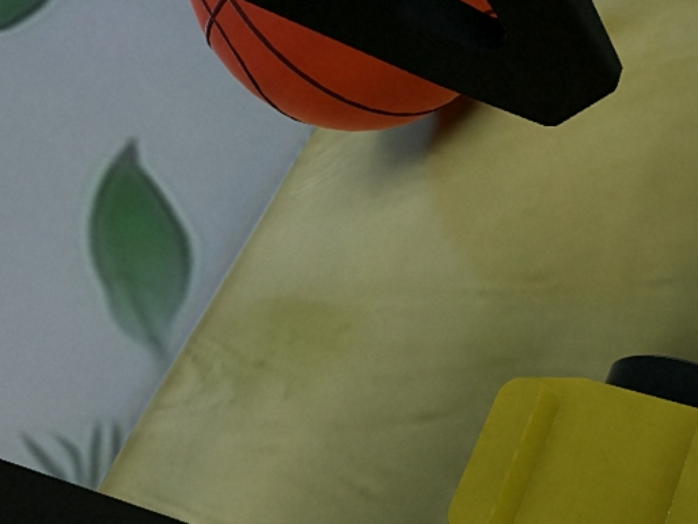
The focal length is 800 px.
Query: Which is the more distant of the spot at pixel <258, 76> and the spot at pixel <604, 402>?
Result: spot at pixel <258, 76>
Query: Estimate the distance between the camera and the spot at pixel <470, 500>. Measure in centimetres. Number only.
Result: 11.7
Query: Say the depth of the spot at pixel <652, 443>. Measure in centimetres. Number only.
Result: 11.0
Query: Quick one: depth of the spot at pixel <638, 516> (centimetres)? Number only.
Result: 10.6
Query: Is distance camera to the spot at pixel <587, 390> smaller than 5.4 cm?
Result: no
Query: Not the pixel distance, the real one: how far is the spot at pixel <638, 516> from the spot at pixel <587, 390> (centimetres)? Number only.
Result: 2.0
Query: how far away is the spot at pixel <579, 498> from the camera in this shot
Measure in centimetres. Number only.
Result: 11.0
